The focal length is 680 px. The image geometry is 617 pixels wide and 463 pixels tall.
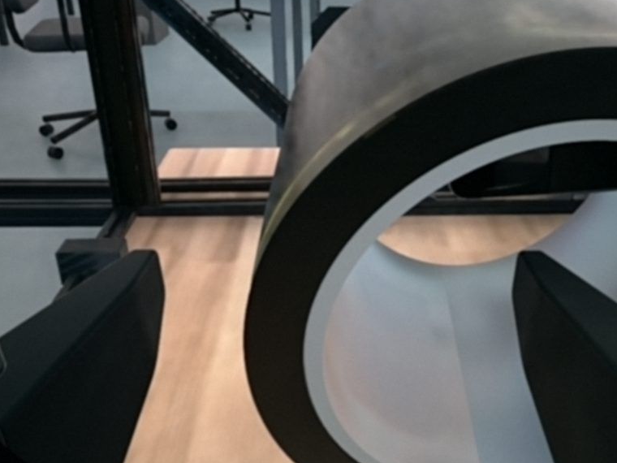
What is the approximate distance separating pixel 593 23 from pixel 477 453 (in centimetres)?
9.3

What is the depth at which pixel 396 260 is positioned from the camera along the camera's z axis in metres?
0.200

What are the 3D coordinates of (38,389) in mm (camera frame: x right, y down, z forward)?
(-33, 19, 85)

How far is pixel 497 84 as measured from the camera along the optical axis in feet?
0.302

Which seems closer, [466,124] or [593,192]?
[466,124]

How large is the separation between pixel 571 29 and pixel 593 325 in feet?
0.141

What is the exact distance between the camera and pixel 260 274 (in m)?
0.107

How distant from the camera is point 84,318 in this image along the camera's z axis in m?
0.099

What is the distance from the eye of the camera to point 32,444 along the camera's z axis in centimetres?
8.4

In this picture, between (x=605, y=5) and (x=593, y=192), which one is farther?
(x=593, y=192)

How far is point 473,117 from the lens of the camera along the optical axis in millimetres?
94

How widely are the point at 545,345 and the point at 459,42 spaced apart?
4.9 cm

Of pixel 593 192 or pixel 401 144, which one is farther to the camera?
pixel 593 192

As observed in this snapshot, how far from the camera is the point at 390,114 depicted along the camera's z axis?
0.309ft

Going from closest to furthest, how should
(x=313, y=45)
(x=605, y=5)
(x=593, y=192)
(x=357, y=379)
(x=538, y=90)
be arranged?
(x=538, y=90), (x=605, y=5), (x=357, y=379), (x=593, y=192), (x=313, y=45)

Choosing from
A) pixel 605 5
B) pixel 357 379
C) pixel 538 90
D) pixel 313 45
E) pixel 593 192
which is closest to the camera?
pixel 538 90

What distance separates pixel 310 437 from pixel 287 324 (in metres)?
0.028

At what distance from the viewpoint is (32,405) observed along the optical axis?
0.083m

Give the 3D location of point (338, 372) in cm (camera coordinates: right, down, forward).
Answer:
(0.6, 2.8, 13.4)

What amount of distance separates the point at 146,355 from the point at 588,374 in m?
0.070

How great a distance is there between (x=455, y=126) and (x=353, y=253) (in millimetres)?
25

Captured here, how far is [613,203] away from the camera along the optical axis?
0.588 ft

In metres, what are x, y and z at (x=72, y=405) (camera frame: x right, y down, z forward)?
(-0.031, 0.023, 0.093)
